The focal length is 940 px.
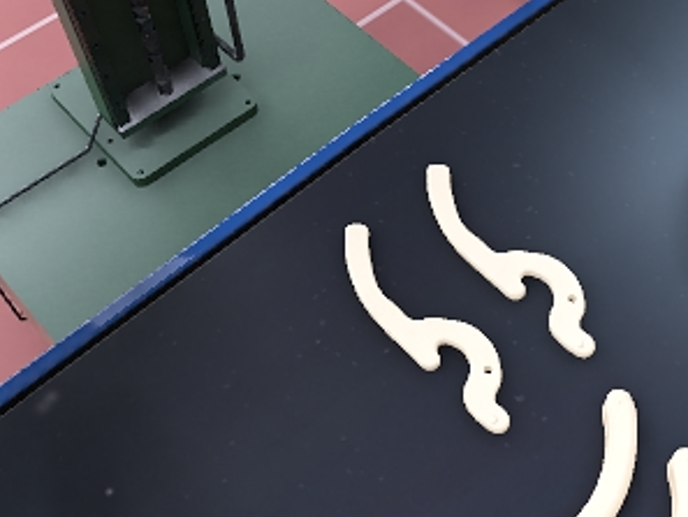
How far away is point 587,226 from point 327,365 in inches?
5.06

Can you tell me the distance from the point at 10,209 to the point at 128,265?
158 mm

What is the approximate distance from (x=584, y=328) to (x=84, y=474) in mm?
204

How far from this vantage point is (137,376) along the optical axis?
1.240 feet

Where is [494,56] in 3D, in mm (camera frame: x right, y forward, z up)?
(74, 463, 98)

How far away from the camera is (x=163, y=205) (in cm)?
103.9

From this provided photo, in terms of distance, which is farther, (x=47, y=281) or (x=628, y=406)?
(x=47, y=281)

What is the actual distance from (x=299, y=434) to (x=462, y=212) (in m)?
0.123

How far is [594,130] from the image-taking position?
1.421 ft

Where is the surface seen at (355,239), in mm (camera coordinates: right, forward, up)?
(5, 402, 8)

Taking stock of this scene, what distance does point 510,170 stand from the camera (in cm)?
42.4

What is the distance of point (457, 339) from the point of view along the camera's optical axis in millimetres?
373

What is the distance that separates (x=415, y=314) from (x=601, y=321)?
0.075 meters

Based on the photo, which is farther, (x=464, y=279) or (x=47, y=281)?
(x=47, y=281)

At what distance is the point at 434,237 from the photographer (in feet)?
1.332

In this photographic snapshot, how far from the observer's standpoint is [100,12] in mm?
963

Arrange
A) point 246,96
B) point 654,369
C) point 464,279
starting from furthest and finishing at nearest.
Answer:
1. point 246,96
2. point 464,279
3. point 654,369

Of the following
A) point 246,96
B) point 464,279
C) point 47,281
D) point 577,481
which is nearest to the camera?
point 577,481

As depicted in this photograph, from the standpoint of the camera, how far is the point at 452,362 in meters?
0.372

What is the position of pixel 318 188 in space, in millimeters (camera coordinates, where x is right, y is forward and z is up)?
(-11, 424, 31)

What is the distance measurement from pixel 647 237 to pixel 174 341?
0.204 metres

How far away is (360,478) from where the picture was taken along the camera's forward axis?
34.8 cm
